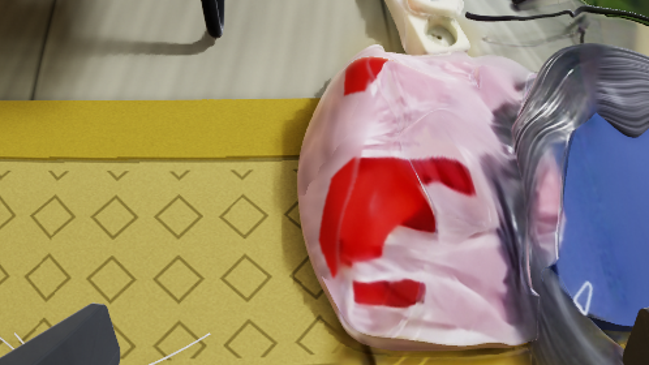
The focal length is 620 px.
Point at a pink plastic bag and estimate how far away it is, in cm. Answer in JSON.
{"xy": [430, 171], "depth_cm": 52.3}
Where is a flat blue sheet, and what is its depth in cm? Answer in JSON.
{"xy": [611, 262], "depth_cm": 55.3}
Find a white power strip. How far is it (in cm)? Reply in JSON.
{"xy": [426, 7], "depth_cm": 68.1}
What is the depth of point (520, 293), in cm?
52.7
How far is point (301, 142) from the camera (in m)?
0.607
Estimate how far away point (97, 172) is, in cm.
54.9
